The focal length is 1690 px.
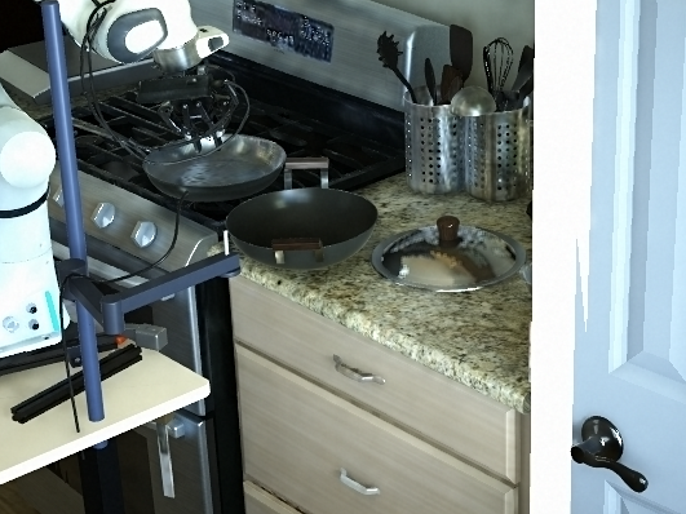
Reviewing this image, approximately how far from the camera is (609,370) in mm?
2326

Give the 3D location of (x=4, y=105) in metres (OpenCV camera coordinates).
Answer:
(-0.541, -0.243, 2.704)

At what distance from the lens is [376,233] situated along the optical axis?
304.7 cm

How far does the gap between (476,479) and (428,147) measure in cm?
74.0

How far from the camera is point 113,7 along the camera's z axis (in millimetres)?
2810

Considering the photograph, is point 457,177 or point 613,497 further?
point 457,177

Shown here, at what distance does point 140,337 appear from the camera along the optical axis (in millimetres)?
2804

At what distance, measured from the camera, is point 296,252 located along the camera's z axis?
2.84 metres

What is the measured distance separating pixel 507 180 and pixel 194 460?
789mm

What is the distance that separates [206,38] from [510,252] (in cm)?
64.0

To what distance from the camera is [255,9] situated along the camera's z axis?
3543mm

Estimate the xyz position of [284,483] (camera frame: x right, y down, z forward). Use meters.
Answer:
(-0.106, 0.414, 3.094)

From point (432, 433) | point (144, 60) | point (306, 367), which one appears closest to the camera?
point (432, 433)

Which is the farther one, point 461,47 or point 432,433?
point 461,47

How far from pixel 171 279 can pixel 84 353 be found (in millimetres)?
252

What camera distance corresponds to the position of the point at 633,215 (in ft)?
7.27

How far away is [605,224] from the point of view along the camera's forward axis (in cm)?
224.7
